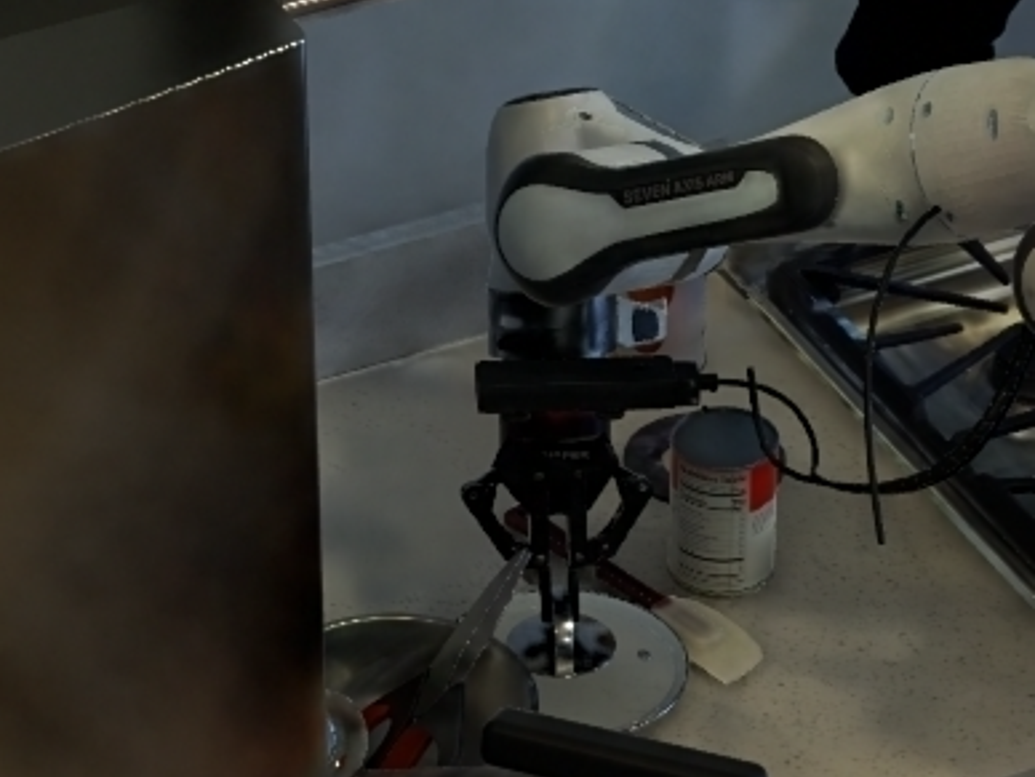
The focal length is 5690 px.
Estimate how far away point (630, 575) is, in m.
3.977
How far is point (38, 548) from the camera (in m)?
3.034
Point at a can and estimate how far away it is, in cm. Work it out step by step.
Position in the image: (721, 489)
Edges: (721, 405), (721, 600)
Span in pixels = 600 − 405 = 195 px
Physical span ≈ 13.5 cm
Depth = focal length × physical span ÷ span in pixels = 5690 × 13.5 ÷ 195 = 393.9 cm
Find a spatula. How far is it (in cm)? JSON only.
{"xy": [684, 618], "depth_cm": 393.1}
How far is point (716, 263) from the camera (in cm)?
377.2
